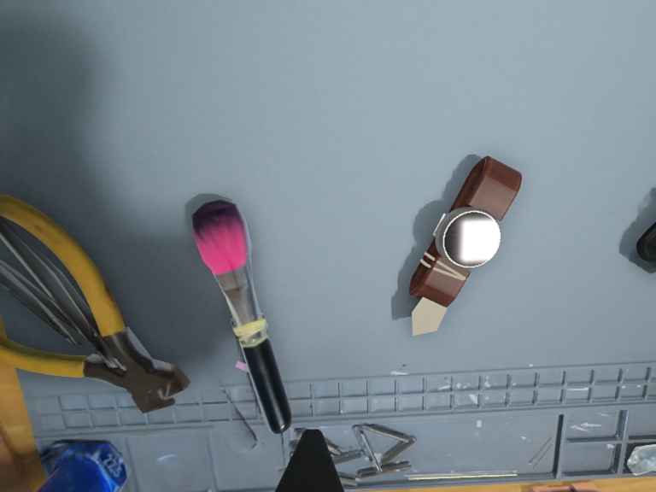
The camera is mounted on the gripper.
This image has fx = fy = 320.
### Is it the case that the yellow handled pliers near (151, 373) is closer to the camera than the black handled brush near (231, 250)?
no

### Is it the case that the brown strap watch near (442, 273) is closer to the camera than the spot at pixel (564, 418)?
yes

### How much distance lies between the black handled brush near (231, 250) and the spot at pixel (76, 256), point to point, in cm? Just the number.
7.7

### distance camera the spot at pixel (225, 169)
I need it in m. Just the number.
0.147

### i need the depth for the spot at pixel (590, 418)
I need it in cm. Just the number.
18.0

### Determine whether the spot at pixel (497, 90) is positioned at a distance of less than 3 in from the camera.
no

